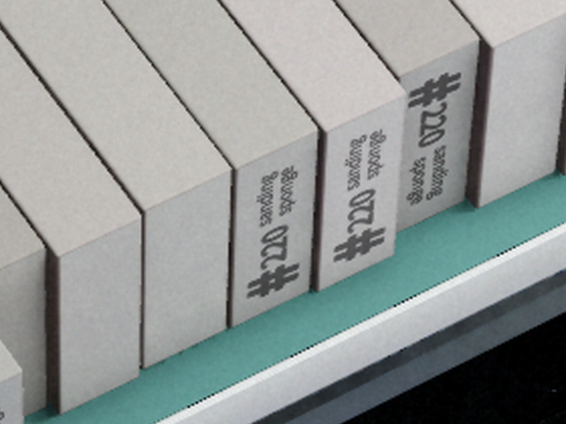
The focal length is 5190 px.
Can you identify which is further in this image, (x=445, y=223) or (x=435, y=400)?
(x=435, y=400)

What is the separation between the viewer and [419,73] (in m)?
1.289

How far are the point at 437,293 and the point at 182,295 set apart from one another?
0.073 m

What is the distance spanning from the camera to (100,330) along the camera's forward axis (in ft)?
4.206

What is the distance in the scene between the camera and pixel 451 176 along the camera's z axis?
4.373 ft

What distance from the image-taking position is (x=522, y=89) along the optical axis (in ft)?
4.310

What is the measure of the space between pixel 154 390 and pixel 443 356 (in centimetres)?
10.1

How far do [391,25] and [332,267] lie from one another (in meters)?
0.068

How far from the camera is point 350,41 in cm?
129.1

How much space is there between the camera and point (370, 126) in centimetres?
128.3

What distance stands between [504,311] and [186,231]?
0.134m

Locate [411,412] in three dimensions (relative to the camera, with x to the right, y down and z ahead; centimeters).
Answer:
(4.3, 6.7, 173.0)

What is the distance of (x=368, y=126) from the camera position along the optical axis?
128.2 centimetres

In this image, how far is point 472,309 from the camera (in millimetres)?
1344

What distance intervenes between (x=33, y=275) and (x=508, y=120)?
140 millimetres

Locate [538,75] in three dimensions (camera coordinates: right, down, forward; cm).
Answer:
(6.5, -3.5, 131.3)

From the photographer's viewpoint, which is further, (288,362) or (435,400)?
(435,400)

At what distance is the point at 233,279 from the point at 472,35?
0.086m

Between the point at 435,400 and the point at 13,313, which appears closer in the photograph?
the point at 13,313

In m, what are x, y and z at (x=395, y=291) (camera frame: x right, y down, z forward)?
(0.029, 0.020, 1.328)

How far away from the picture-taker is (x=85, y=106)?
1275 millimetres
